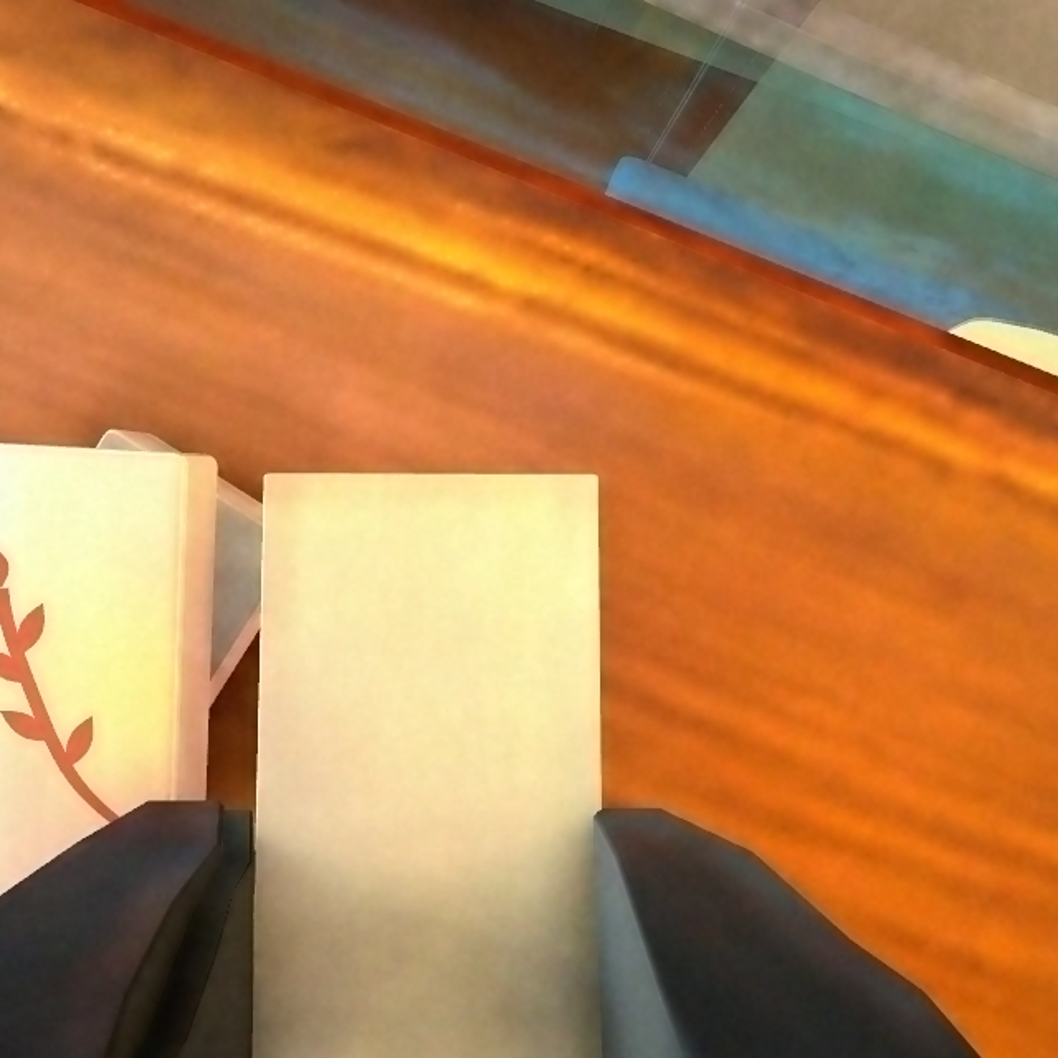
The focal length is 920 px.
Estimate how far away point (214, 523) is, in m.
0.118
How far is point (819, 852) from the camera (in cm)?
13.8
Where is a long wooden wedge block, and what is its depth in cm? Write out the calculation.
Pixel: (424, 577)
Opposite edges: (258, 765), (600, 765)
Size in pixels = 600 - 258 = 342 px
True size ≈ 2.9 cm
Distance from the camera = focal length × true size / size in pixels = 920 × 2.9 / 342 = 7.8 cm
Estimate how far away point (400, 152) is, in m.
0.131
